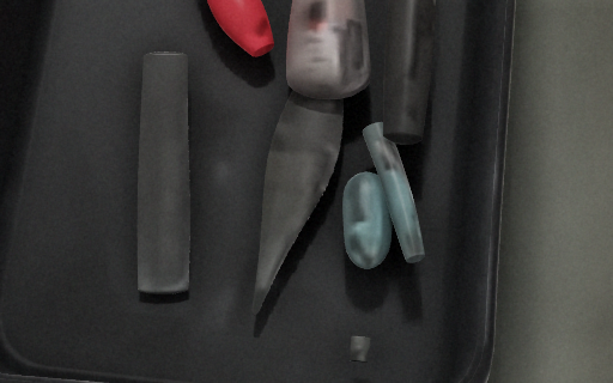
dist the translucent teal tube at 393,169 to the teal oval block at 371,214?
1.5 cm
Roughly how long would you say the translucent teal tube is?
4.4 cm
distance camera the grey flat bar
48.7 cm
Estimate the distance from the camera to the dark grey rod.
47.4 cm
In the real world, how wide is the grey flat bar?
1.5 cm
